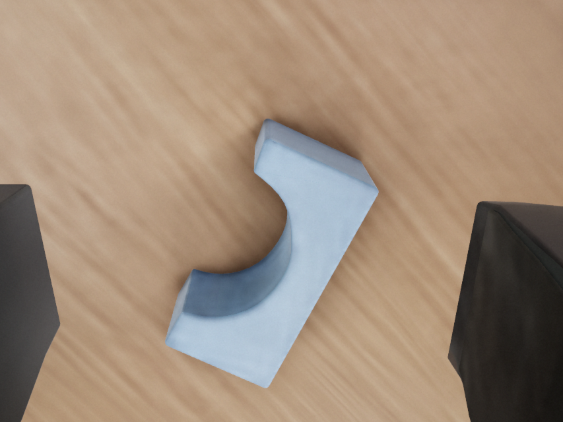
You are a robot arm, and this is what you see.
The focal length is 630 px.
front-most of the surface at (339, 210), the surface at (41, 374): The surface at (339, 210).
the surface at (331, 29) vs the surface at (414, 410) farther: The surface at (414, 410).
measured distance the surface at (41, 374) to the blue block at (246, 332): 3 inches.
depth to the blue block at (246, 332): 6 inches.
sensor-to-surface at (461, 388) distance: 8 inches.
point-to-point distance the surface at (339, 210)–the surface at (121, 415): 4 inches.
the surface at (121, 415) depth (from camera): 8 inches.
